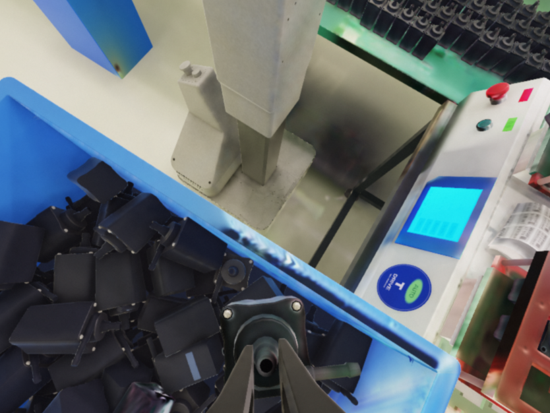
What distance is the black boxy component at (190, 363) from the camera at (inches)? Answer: 10
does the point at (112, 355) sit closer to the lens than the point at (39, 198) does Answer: yes
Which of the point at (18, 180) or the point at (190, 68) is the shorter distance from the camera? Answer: point at (18, 180)
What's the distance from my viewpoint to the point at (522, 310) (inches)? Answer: 12
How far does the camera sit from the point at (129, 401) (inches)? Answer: 9
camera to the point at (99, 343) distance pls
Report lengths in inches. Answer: 10
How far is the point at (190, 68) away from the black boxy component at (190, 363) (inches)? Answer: 33
